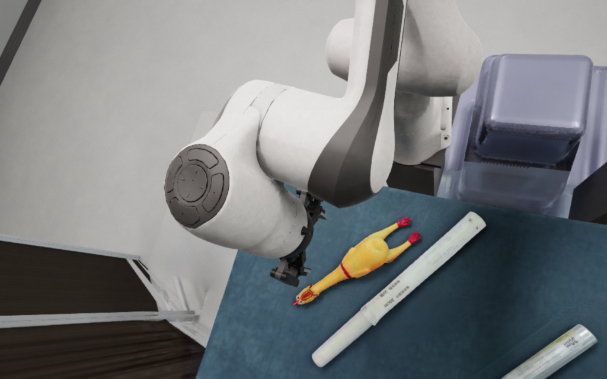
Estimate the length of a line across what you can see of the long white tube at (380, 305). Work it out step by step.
Physical size: about 48.0 cm
Edges: (315, 363), (480, 217)
Apparent size = sqrt((480 - 315)^2 + (363 - 217)^2) = 220 px
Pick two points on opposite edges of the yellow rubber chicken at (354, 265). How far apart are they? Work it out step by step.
Physical size: about 6.4 cm
Edges: (347, 251), (360, 276)
Apparent size = sqrt((360 - 347)^2 + (276 - 251)^2) = 28 px
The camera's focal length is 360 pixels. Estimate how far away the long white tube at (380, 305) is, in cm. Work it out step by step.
Depth = focal length * physical size / apparent size = 360 * 48.0 / 220 = 78.5 cm
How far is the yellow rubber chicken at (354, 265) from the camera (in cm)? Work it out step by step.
Depth = focal length * physical size / apparent size = 360 * 6.4 / 28 = 82.3 cm
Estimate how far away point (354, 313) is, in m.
0.837
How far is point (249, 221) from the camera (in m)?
0.322
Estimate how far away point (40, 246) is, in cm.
149.2
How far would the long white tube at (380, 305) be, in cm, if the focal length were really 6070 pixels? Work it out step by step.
Depth = focal length * physical size / apparent size = 6070 * 48.0 / 220 = 1324.4 cm
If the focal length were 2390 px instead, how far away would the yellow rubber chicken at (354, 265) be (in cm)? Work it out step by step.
Depth = focal length * physical size / apparent size = 2390 * 6.4 / 28 = 546.3 cm
